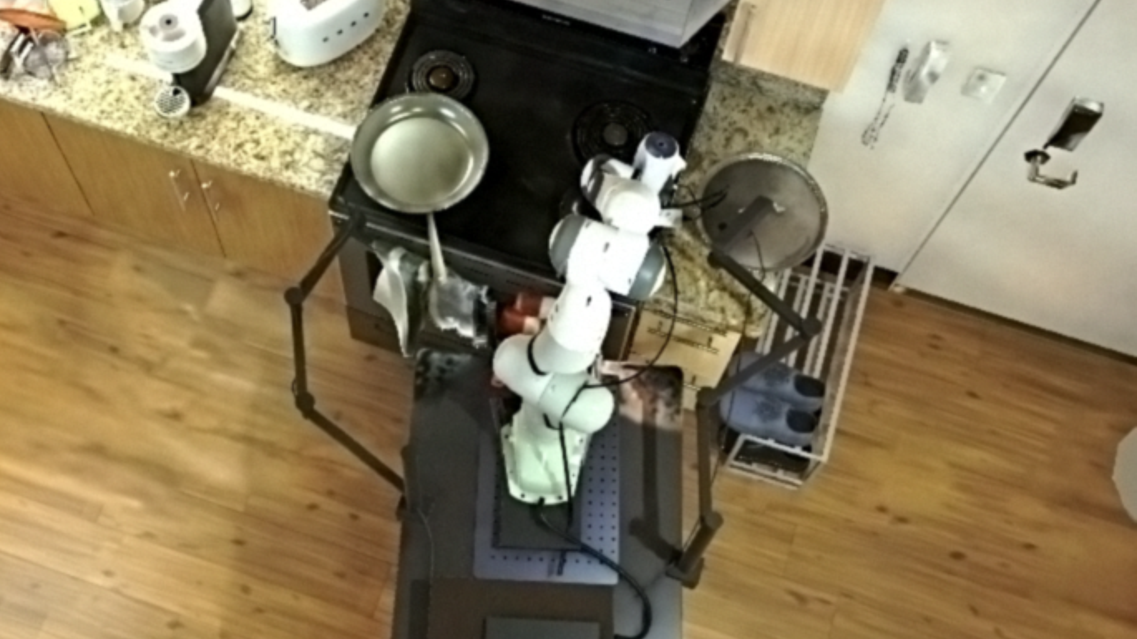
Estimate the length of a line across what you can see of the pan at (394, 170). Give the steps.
Actual span ≈ 28.2 cm
Opposite edges: (391, 209), (486, 138)
Span in pixels = √((486 - 391)² + (209 - 138)²) = 119 px
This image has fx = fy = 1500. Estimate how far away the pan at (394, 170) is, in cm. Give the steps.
Distance from the camera = focal length × actual span / span in pixels = 1500 × 28.2 / 119 = 355.5 cm
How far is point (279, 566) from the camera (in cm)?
402.8
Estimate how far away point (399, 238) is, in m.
3.504
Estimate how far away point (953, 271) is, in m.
4.195
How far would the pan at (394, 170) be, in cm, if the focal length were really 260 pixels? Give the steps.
Distance from the camera = focal length × actual span / span in pixels = 260 × 28.2 / 119 = 61.6 cm
